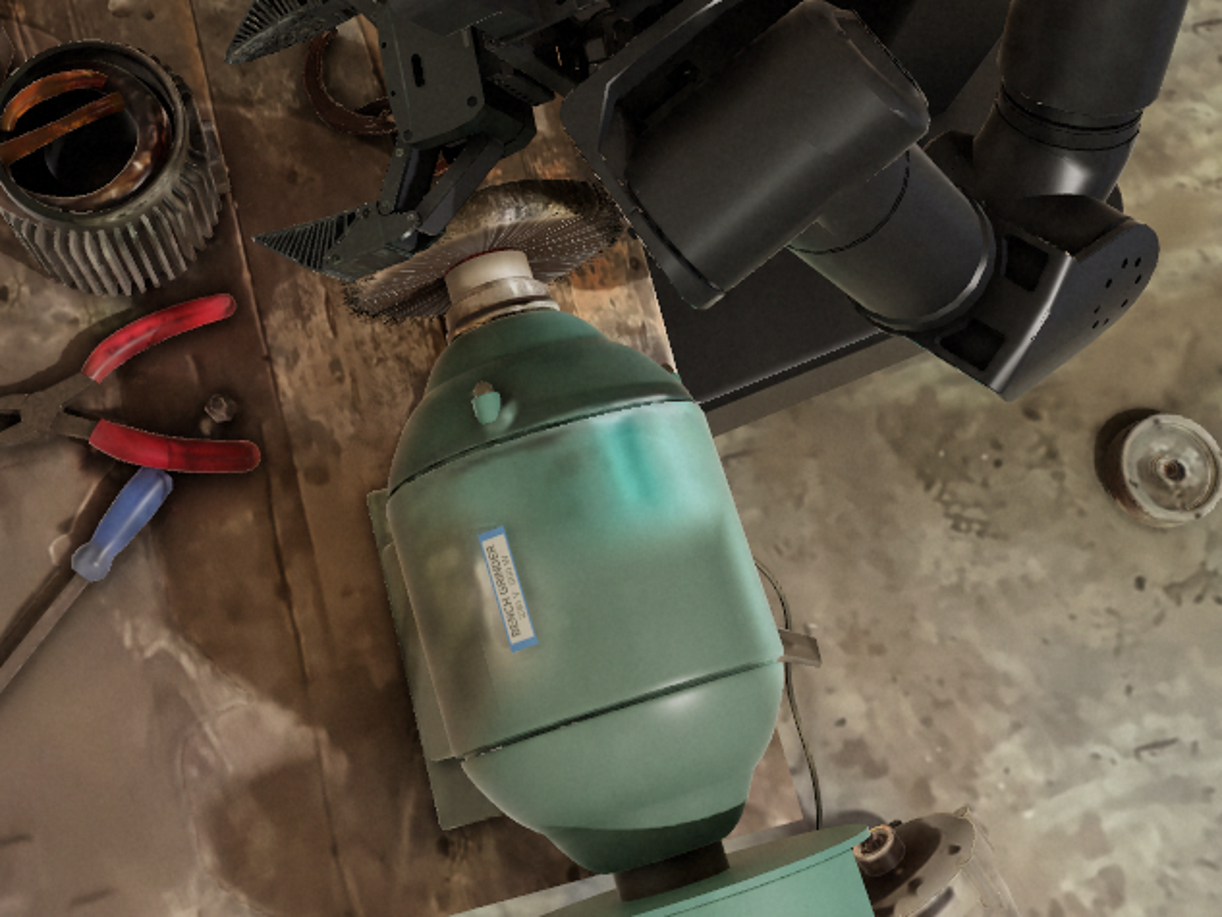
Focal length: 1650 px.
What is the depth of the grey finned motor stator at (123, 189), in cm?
106.2
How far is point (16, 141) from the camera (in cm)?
99.0
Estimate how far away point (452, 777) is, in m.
0.996
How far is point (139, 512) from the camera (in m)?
1.027
